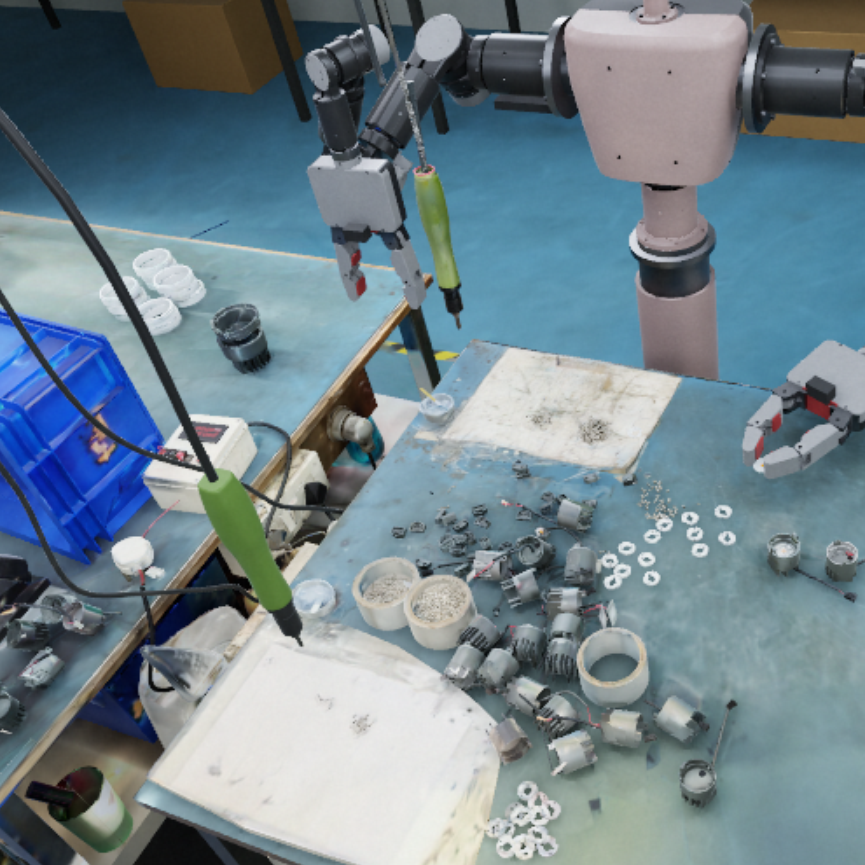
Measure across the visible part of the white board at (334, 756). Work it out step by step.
Actual span ≈ 31.2 cm
Opposite edges: (301, 848), (378, 638)
Apparent span = √((378 − 301)² + (848 − 638)²) = 224 px
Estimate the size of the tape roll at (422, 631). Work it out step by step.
Actual span ≈ 11.0 cm
Opposite edges: (434, 574), (447, 649)
Apparent span = √((447 − 434)² + (649 − 574)²) = 76 px
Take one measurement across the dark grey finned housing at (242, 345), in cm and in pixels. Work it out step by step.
Actual span ≈ 13.0 cm
Opposite edges: (231, 305), (250, 371)
Apparent span = √((250 − 231)² + (371 − 305)²) = 69 px
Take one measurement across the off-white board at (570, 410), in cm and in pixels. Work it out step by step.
Actual span ≈ 35.4 cm
Opposite edges: (463, 406), (661, 414)
Apparent span = √((661 − 463)² + (414 − 406)²) = 198 px
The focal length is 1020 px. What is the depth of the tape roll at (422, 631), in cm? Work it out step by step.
Distance from the camera = focal length × actual span / apparent span = 1020 × 11.0 / 76 = 147.6 cm
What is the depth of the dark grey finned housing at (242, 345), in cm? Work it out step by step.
Distance from the camera = focal length × actual span / apparent span = 1020 × 13.0 / 69 = 192.2 cm
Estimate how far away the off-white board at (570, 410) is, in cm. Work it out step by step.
Distance from the camera = focal length × actual span / apparent span = 1020 × 35.4 / 198 = 182.4 cm
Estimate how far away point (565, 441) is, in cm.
171.9
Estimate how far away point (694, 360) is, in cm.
206.1
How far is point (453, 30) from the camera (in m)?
1.787
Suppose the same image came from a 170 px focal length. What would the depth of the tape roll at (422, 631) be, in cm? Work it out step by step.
Distance from the camera = focal length × actual span / apparent span = 170 × 11.0 / 76 = 24.6 cm
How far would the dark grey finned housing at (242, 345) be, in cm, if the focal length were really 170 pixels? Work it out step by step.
Distance from the camera = focal length × actual span / apparent span = 170 × 13.0 / 69 = 32.0 cm
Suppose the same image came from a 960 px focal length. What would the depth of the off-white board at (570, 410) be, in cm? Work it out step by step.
Distance from the camera = focal length × actual span / apparent span = 960 × 35.4 / 198 = 171.6 cm
